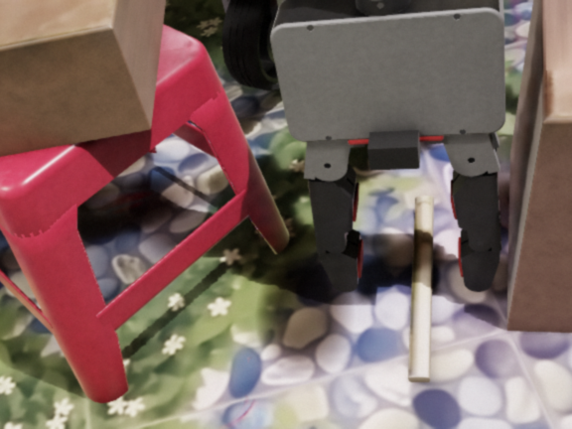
Question: What depth does the camera see the surface at 259,391 at? Round it. Don't use digits.
Answer: Eighty-six centimetres.

Question: What depth does the camera see the thin tan stick at pixel 418,296 at? Round it. Don't use digits.
Answer: Eighty-nine centimetres.

Question: What depth does the camera see the surface at 252,5 at? Round it. Don't use digits.
Answer: One hundred five centimetres.

Question: What depth does the camera see the red plastic stool at pixel 40,237 at? Round it. Don't use digits.
Answer: Seventy-five centimetres.

Question: What depth does the camera see the surface at 513,236 at? Round it. Don't use digits.
Answer: Eighty-seven centimetres.

Question: What depth does the camera see the surface at 549,192 at? Round it. Don't use digits.
Answer: Seventy-three centimetres.

